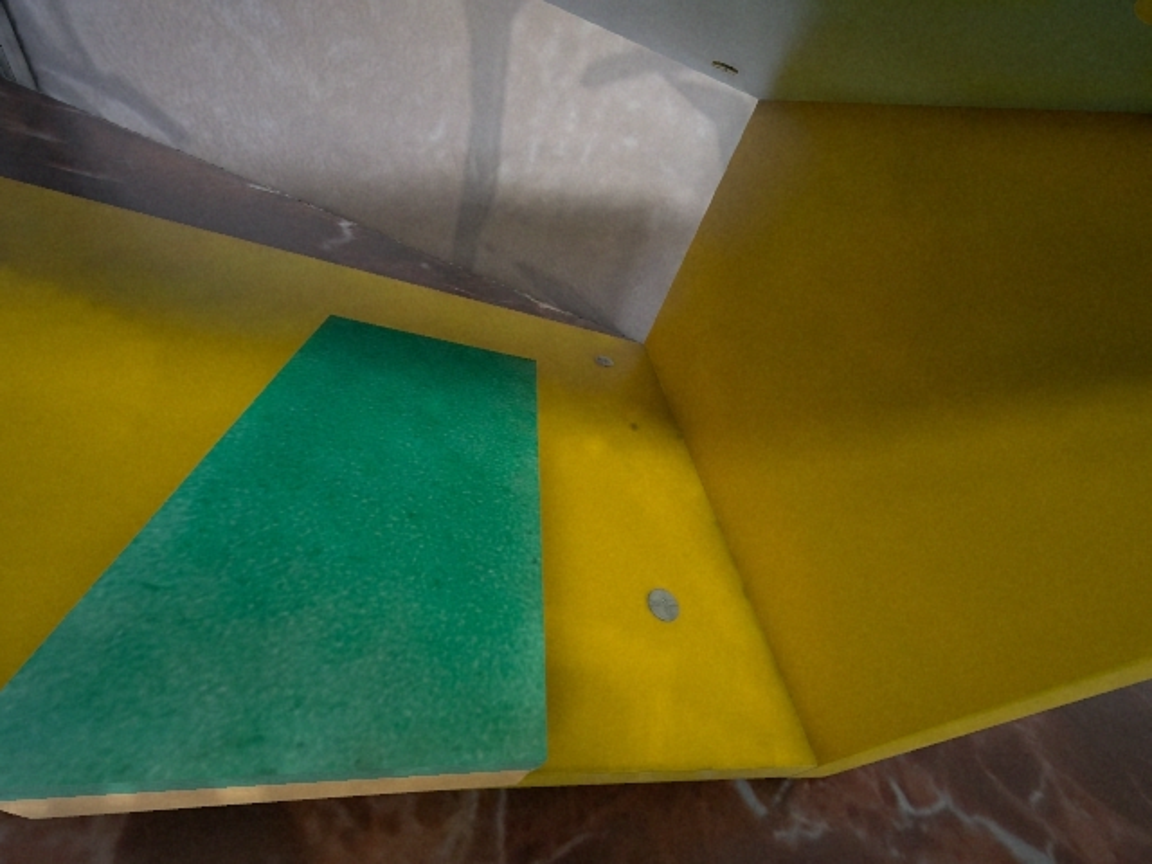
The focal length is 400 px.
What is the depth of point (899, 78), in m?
0.09
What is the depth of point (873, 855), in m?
0.09
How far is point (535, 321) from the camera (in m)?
0.22
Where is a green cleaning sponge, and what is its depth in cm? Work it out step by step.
Pixel: (375, 540)
Opposite edges: (262, 388), (274, 800)
Apparent size = √((274 − 262)² + (800 − 388)²) = 412 px
Actual size ≈ 7.9 cm
Distance from the camera = focal length × actual size / apparent size = 400 × 7.9 / 412 = 7.7 cm
